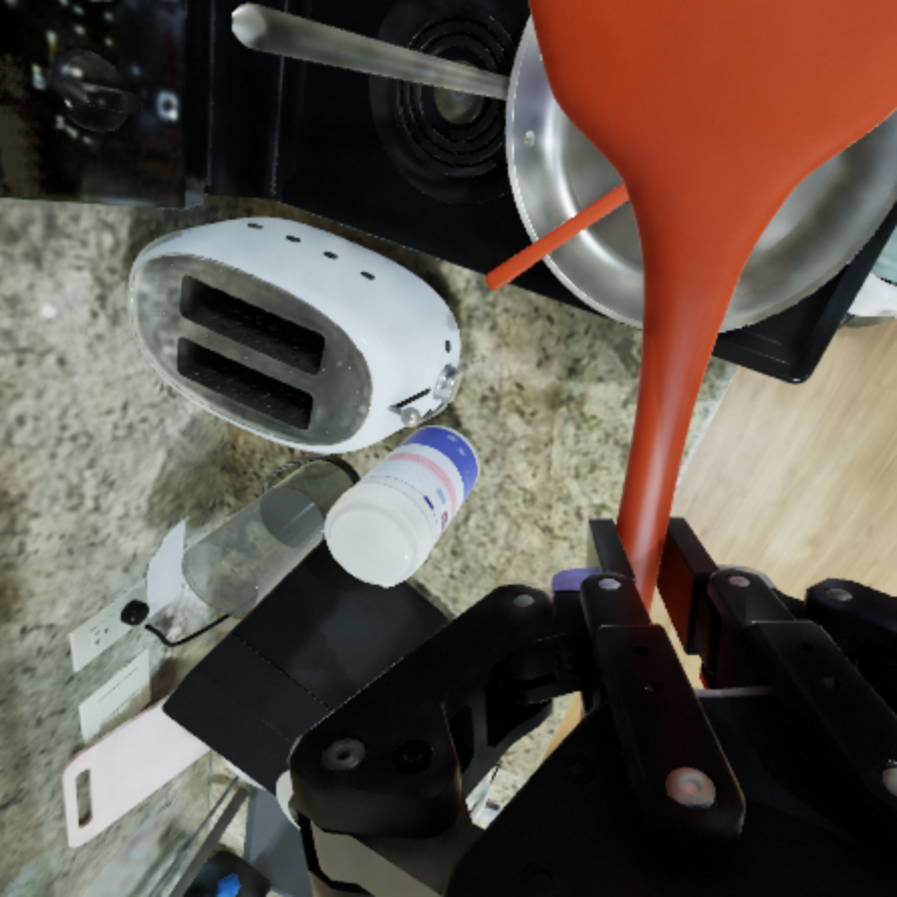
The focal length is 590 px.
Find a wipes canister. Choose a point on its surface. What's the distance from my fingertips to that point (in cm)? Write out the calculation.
Where the fingertips would meet: pixel (635, 548), depth ≈ 17.1 cm
Wipes canister: pixel (390, 515), depth ≈ 56.6 cm
Forward = object depth − fingertip depth = 56.6 − 17.1 = 39.5 cm
Right of the fingertips ≈ -15.8 cm
Down from the fingertips ≈ 0.9 cm
Total distance = √(forward² + right² + down²) = √(39.5² + (-15.8)² + 0.9²) = 42.6 cm
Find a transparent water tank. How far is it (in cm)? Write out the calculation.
Position in the image: (291, 513)
Edges: (198, 598), (346, 461)
Apparent size = √((346 − 198)² + (598 − 461)²) = 202 px
Actual size ≈ 24.5 cm
Distance from the camera = focal length × actual size / apparent size = 590 × 24.5 / 202 = 71.6 cm
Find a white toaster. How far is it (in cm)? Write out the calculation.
Position in the image: (244, 317)
Edges: (251, 430), (335, 235)
Apparent size = √((335 − 251)² + (430 − 235)²) = 212 px
Actual size ≈ 22.2 cm
Distance from the camera = focal length × actual size / apparent size = 590 × 22.2 / 212 = 61.8 cm
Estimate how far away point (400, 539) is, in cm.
56.8
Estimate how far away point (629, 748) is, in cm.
7.7
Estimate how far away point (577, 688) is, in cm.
12.4
